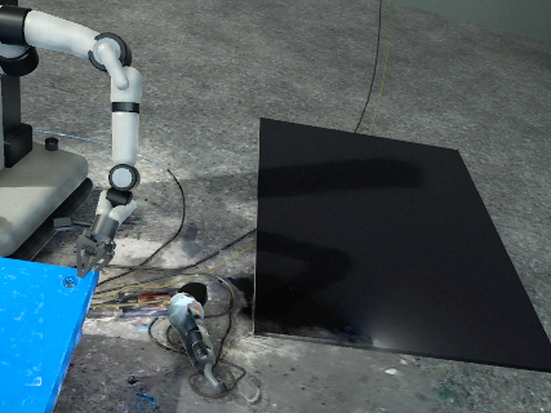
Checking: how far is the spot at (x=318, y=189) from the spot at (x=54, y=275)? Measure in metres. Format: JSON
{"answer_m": 1.2}

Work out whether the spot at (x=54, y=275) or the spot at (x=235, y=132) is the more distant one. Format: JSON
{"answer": "spot at (x=235, y=132)"}

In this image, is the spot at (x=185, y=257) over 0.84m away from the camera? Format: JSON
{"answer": true}

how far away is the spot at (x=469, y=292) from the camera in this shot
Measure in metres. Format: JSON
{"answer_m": 2.1}

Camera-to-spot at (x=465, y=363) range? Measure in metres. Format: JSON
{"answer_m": 1.9}

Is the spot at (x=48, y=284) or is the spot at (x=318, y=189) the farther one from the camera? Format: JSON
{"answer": "spot at (x=318, y=189)"}

